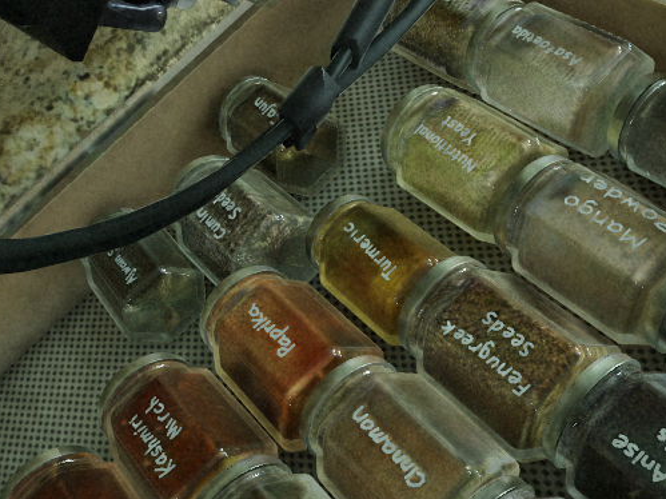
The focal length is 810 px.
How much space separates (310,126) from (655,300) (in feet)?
0.76

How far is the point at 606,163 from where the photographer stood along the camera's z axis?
503 millimetres

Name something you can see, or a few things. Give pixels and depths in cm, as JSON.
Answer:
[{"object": "tan spice jar", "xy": [393, 464], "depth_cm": 37.8}]

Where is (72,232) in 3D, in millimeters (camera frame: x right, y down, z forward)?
(-67, -4, 209)

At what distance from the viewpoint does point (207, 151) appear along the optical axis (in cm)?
62.0

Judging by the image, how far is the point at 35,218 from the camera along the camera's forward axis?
557 millimetres

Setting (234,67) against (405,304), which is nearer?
(405,304)

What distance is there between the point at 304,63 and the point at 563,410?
0.37m

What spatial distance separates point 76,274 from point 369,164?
0.23 metres

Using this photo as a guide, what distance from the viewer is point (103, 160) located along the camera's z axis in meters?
0.57

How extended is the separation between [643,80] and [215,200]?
0.876ft

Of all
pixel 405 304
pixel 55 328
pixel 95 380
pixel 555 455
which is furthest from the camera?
pixel 55 328

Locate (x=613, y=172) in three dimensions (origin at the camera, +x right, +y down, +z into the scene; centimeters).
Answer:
(17.4, -4.8, 49.8)

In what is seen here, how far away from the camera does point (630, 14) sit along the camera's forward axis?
475 mm

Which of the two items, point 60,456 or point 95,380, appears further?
point 95,380

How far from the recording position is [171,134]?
59.1 centimetres

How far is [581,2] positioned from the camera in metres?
0.50

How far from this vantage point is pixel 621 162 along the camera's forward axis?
1.638ft
